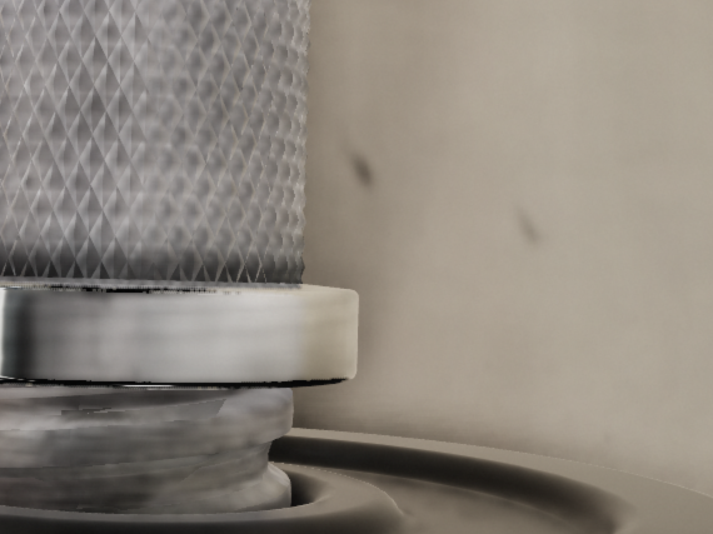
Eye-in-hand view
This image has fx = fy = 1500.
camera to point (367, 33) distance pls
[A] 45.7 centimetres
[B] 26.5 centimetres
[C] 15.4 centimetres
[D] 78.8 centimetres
C
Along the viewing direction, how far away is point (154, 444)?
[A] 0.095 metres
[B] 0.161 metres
A
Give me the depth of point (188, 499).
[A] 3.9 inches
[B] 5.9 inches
A
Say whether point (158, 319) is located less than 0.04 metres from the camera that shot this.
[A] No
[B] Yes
A
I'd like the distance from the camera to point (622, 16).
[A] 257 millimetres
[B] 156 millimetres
B
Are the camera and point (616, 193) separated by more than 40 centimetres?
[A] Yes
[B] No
B
